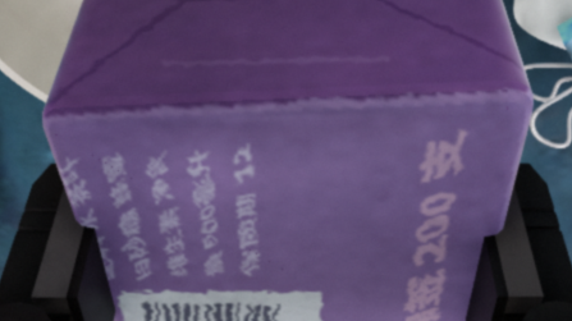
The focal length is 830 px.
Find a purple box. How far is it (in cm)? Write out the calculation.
Position in the image: (293, 216)
Edge pixels: (44, 133), (527, 133)
Span in pixels = 527 - 44 = 483 px
Actual span ≈ 6.6 cm
Depth = focal length * actual span / span in pixels = 830 * 6.6 / 483 = 11.3 cm
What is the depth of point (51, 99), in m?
0.12
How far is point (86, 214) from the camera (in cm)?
12.6
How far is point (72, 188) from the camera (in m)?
0.12
